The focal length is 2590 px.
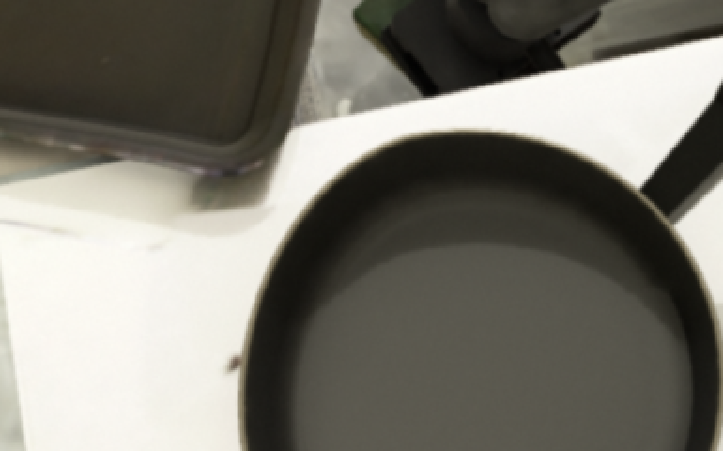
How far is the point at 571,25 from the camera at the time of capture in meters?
1.41

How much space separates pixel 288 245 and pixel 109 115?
0.14 meters

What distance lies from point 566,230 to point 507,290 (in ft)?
0.12

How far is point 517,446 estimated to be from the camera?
3.480 feet

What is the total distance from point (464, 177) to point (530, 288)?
55 millimetres

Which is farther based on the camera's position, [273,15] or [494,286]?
[273,15]

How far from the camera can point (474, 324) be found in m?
1.08

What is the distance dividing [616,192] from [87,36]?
0.26 metres

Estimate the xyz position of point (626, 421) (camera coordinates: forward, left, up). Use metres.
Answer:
(1.059, -0.108, -0.080)

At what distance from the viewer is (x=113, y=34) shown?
1.17 meters

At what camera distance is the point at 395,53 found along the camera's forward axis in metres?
1.43

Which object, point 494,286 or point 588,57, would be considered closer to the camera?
point 494,286

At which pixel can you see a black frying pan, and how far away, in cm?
(536, 305), 107.6 cm

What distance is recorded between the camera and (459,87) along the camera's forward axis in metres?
1.40

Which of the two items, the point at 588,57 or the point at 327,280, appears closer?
the point at 327,280

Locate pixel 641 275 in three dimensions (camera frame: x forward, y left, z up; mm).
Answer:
(1075, -116, -21)

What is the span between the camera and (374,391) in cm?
107.3

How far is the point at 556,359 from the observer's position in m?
1.07
